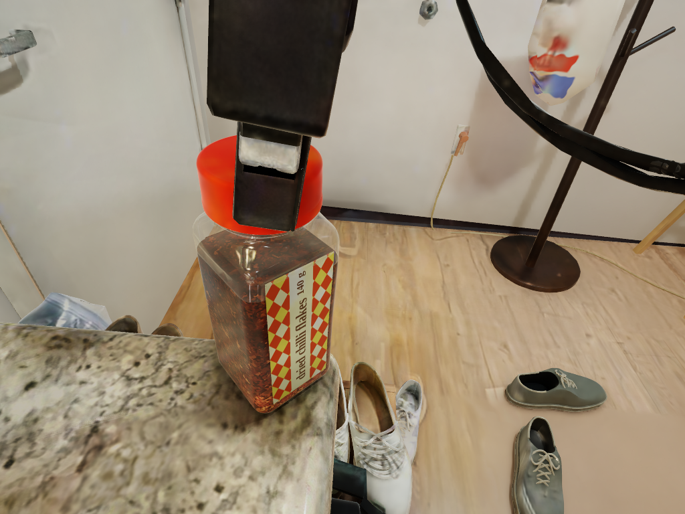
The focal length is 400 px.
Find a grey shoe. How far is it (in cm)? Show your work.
Location: (526, 385)
Edge pixels: (507, 385), (605, 393)
Size in pixels = √((605 - 507)² + (393 - 385)²) = 98 px
Actual size ≈ 29.9 cm
Depth = focal length · actual size / size in pixels = 400 · 29.9 / 98 = 122.0 cm
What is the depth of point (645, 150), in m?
1.64
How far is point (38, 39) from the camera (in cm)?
75.6
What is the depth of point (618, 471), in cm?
106.9
